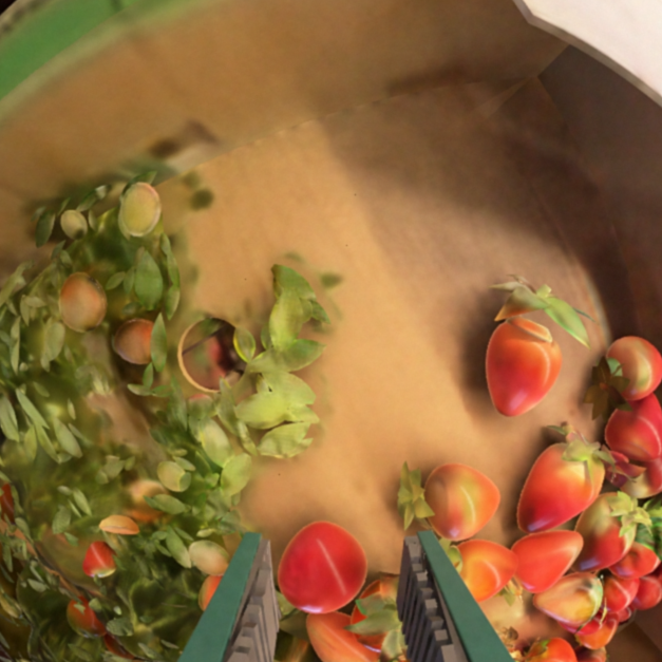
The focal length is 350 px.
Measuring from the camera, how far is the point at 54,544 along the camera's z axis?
73 millimetres

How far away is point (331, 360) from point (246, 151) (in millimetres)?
70

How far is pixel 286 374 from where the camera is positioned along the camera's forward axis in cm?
9.3

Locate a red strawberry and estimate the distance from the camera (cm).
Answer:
(329,582), 7.3 cm

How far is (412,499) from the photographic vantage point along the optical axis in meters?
0.091

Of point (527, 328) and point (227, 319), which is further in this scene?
point (227, 319)

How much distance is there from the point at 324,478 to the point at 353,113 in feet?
0.382

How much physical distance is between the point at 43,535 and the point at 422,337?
5.55 inches

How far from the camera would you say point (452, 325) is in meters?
0.100

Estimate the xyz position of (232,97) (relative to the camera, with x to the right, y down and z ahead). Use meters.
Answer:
(-0.025, -0.060, 0.073)

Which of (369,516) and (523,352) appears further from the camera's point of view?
(369,516)

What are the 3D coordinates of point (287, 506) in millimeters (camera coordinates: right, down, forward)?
(-14, 56, 100)

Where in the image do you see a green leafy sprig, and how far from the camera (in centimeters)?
(294, 298), 8.9 centimeters

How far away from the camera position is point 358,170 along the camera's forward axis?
98 millimetres

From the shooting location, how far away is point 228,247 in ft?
0.322

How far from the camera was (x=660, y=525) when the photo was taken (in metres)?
0.073

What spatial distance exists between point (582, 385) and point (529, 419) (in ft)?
0.084

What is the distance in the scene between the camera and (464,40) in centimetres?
7.0
